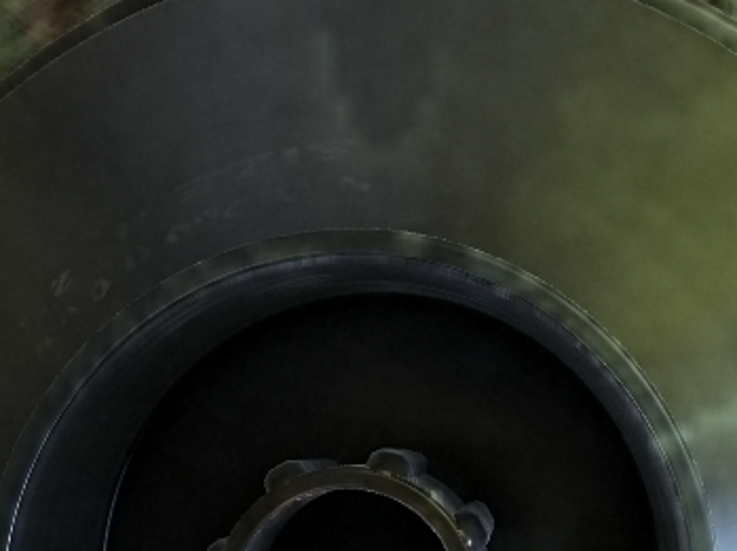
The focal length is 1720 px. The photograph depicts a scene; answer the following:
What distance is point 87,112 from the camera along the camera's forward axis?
0.561 feet

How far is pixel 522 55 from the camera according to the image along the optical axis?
16.5cm

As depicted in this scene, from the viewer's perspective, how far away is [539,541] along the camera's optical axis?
0.508 ft

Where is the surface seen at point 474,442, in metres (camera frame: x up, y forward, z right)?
(-0.015, 0.156, 0.010)

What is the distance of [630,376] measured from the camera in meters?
0.129

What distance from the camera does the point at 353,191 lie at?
0.149 meters

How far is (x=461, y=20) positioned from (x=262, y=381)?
41mm

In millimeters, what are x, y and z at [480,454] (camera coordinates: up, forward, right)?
(-16, 156, 10)

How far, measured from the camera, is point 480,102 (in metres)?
0.159

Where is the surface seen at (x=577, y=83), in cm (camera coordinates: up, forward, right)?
(1.8, 16.4, 2.0)

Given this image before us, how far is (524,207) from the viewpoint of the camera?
14.8 centimetres

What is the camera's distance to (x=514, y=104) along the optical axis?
0.522 ft

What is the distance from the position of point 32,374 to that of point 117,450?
0.010 meters

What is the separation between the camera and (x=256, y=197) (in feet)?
0.493
